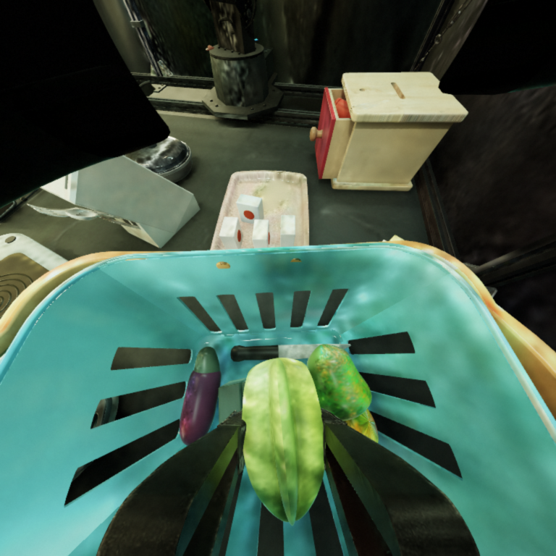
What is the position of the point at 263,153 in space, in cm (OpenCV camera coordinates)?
(-3.2, -28.5, 37.0)

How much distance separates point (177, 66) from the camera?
1.675 feet

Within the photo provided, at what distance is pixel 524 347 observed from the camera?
3.12 inches

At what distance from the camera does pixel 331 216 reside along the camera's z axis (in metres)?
0.286

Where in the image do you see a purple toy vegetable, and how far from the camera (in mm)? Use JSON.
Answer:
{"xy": [193, 412], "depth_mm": 144}

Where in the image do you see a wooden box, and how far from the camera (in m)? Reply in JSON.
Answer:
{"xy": [359, 152], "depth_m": 0.261}

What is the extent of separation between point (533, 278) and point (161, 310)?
34.9 cm

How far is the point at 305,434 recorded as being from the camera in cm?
9.0

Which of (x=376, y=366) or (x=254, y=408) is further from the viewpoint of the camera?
(x=376, y=366)

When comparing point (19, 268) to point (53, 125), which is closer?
point (53, 125)

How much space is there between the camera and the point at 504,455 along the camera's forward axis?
74 mm

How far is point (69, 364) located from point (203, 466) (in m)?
0.100

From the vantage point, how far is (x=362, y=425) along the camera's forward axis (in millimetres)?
130

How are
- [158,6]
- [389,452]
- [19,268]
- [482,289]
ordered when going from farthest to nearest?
1. [158,6]
2. [19,268]
3. [482,289]
4. [389,452]

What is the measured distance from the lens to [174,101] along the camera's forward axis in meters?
0.442

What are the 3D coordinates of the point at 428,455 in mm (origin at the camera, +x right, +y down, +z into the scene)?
(145, 170, 155)

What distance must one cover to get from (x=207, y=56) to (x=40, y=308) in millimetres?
794

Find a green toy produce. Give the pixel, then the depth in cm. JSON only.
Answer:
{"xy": [271, 386], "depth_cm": 9.4}

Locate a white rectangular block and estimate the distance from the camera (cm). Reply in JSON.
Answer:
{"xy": [249, 205], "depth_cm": 24.0}

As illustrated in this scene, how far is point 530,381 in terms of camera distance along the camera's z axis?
0.226 ft

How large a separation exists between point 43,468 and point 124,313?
79mm
